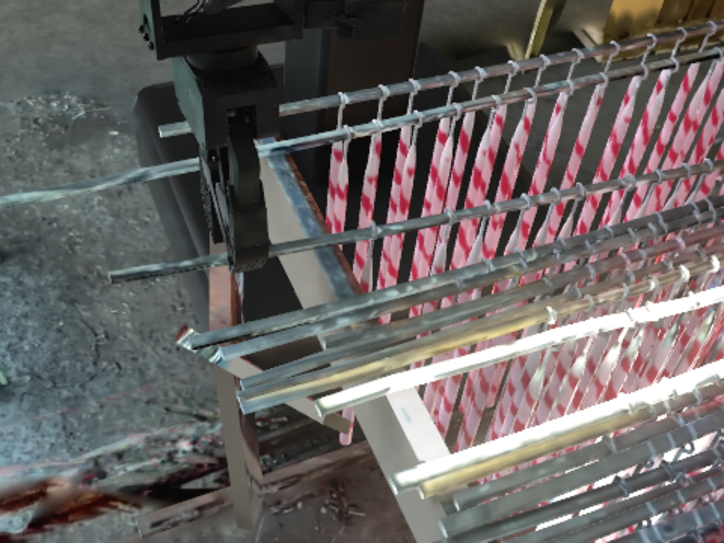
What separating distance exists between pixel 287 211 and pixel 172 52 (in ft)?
0.819

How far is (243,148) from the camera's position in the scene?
2.047ft

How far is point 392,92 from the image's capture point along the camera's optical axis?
918 millimetres

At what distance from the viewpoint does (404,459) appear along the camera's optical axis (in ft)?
2.196

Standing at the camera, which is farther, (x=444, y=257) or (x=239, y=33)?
(x=444, y=257)

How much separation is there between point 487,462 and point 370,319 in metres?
0.152

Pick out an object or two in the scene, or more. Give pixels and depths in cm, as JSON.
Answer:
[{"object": "grey rod", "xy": [631, 184], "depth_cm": 84.2}]

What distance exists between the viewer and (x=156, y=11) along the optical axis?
0.565m

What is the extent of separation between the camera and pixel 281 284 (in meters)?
1.293

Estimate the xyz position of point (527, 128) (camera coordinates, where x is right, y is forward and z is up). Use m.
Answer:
(0.187, 1.040, 0.161)

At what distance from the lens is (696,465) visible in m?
0.674

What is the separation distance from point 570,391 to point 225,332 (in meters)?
0.315

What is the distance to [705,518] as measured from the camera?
0.637m

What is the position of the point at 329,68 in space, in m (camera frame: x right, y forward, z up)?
(-0.045, 1.267, 0.279)

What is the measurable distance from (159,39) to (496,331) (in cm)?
33.6

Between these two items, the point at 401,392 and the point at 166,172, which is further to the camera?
the point at 166,172

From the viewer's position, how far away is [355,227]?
1380 millimetres

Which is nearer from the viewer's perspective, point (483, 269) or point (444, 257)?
point (483, 269)
